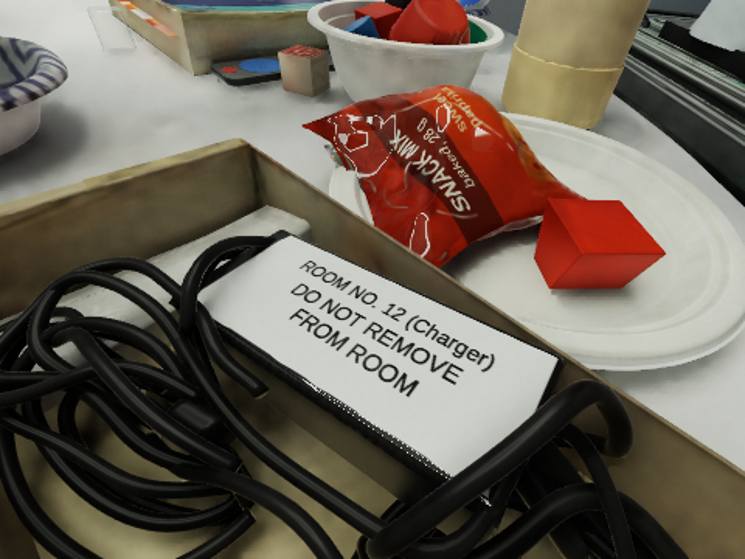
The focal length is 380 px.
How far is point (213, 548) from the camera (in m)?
0.090
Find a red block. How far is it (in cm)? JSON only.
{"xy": [590, 252], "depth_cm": 15.3}
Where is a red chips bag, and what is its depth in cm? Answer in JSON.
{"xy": [415, 191], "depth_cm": 18.0}
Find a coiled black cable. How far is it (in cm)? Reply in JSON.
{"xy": [211, 413], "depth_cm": 9.2}
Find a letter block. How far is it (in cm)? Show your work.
Pixel: (304, 64)
Edge pixels: (281, 73), (328, 69)
Apparent size = sqrt((328 - 281)**2 + (73 - 69)**2) = 47 px
Real size ~ 4.0 cm
Depth = focal length * real size / apparent size = 380 * 4.0 / 47 = 32.3 cm
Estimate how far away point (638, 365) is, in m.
0.135
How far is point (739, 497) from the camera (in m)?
0.087
